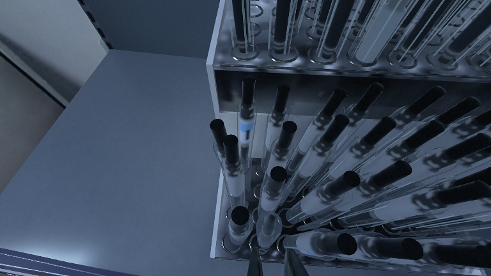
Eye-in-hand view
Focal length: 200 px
The lateral correction needed for the spot at pixel (217, 68) is to the left.
Between the spot at pixel (259, 65) and the spot at pixel (85, 267), the end-of-arm tool is nearest to the spot at pixel (259, 65).
Along the camera's viewing axis, the spot at pixel (217, 68) is 10cm out.
